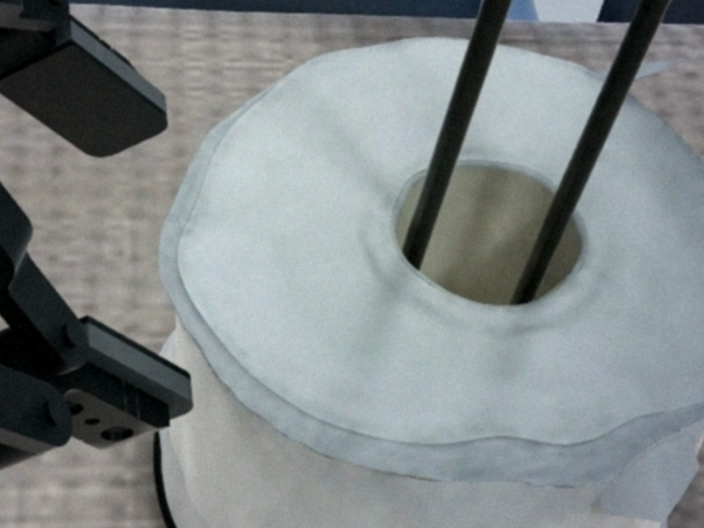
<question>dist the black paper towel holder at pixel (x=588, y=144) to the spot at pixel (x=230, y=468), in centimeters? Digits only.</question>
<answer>10.6</answer>
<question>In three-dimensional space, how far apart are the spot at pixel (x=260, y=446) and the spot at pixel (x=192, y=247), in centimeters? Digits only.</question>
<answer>4.4</answer>
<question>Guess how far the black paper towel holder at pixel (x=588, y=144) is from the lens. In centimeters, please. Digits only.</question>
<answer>35.3</answer>
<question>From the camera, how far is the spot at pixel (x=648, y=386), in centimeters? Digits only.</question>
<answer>35.8</answer>
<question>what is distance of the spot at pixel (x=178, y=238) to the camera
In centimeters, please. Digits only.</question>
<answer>36.9</answer>
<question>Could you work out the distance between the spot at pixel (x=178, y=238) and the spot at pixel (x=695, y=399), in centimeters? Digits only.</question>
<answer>11.2</answer>
